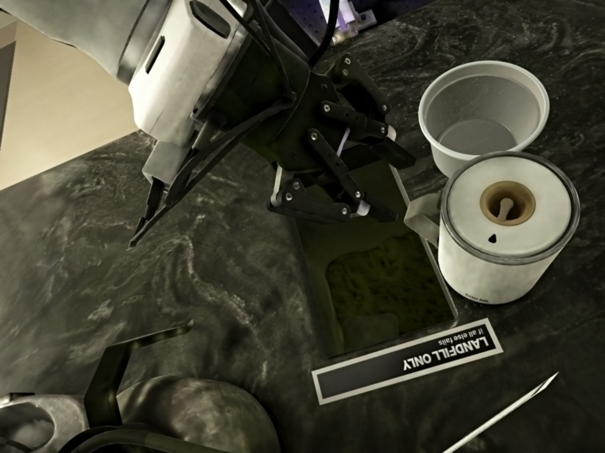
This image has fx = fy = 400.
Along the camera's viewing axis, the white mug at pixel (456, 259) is 0.325m out.
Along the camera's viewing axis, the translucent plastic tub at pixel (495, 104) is 0.446m out.
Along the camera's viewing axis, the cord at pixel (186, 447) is 0.231m out.
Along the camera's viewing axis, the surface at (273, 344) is 0.440m out.
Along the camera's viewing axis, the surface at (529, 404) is 0.351m out.
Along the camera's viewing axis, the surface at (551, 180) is 0.291m out.
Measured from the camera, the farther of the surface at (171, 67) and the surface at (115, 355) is the surface at (115, 355).
